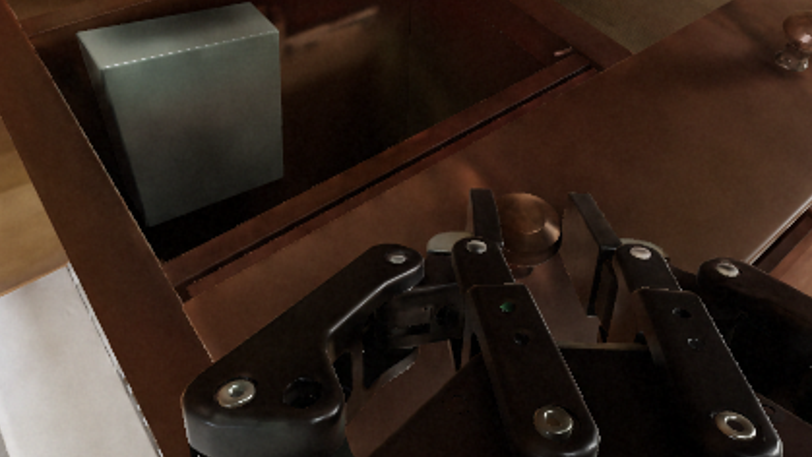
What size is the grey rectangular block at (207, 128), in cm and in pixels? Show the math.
Actual span: about 20.5 cm
Edges: (171, 15), (230, 197)
Apparent span = sqrt((230 - 171)^2 + (197 - 15)^2) = 191 px
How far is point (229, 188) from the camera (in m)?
0.616
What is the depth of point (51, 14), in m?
0.463
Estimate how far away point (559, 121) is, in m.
0.224
